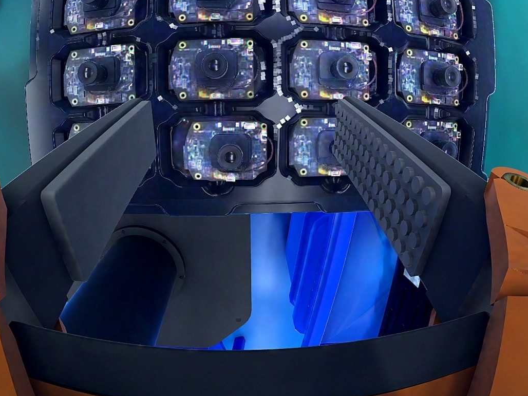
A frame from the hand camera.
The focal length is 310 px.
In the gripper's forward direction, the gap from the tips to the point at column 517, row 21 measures 4.5 in.
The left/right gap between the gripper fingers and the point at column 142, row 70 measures 2.6 in left.
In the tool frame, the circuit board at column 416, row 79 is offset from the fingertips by 4.9 in right, 0.2 in up and 3.6 in forward.
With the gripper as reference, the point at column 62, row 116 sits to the left.
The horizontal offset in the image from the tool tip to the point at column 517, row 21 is 10.0 in right.
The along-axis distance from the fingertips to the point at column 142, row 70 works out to 3.8 in.
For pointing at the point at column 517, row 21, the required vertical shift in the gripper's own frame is up.
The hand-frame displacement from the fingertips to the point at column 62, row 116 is 4.8 in left, 0.7 in down and 3.0 in forward.
